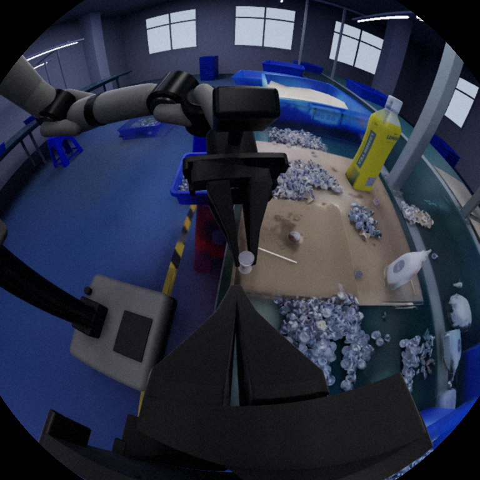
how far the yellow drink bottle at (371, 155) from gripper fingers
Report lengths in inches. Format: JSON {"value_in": 15.6}
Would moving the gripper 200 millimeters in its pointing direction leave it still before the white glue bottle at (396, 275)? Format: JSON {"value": false}
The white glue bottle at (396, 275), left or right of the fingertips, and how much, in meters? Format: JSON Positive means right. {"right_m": 0.250}
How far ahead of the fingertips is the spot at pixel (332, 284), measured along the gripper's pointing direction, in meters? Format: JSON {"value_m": 0.110}
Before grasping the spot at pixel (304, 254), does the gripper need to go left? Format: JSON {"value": false}
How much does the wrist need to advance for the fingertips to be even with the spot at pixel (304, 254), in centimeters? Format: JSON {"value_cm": 15.3}
